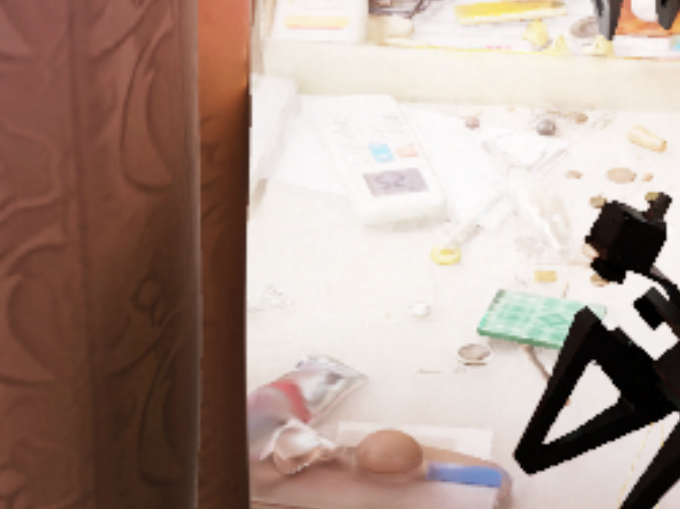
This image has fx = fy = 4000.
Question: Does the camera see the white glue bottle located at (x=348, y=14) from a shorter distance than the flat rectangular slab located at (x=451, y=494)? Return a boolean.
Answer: False

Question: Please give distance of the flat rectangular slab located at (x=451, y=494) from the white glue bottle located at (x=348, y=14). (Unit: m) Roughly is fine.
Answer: ~0.5 m

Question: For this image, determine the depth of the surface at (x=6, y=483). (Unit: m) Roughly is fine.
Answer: ~1.7 m

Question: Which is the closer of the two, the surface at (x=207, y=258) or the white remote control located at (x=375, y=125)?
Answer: The surface at (x=207, y=258)

